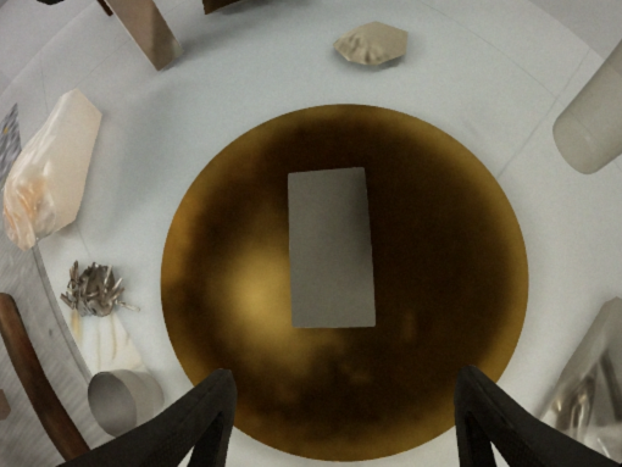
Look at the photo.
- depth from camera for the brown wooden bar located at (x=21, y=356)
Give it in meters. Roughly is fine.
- 0.23 metres.
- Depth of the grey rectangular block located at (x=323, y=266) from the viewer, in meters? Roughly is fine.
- 0.19 metres.
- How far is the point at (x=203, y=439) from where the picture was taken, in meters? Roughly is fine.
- 0.08 metres.
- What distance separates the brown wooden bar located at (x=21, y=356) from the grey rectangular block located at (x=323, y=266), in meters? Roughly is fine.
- 0.40 metres.
